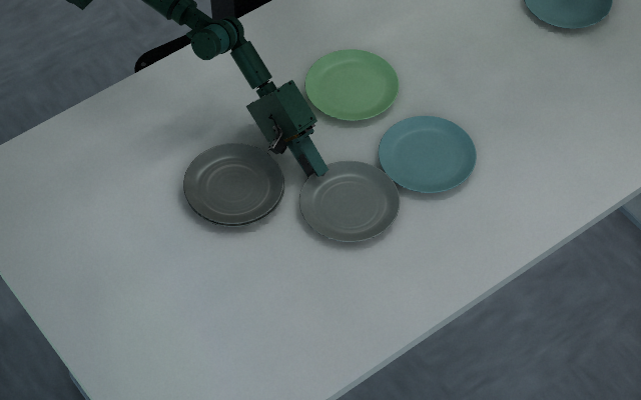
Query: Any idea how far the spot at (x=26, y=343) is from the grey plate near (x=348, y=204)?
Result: ~1.08 m
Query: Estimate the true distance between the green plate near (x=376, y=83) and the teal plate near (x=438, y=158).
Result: ~0.22 m
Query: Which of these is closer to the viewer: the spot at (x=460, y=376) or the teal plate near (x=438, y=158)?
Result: The teal plate near (x=438, y=158)
